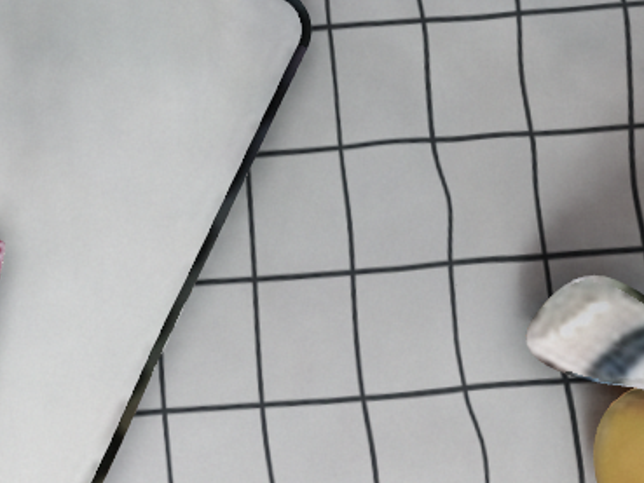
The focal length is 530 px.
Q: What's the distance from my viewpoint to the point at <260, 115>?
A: 207 mm.
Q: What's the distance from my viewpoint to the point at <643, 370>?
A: 231 mm.
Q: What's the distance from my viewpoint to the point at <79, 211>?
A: 177 mm.
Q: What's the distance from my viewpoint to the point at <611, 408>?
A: 249 mm.
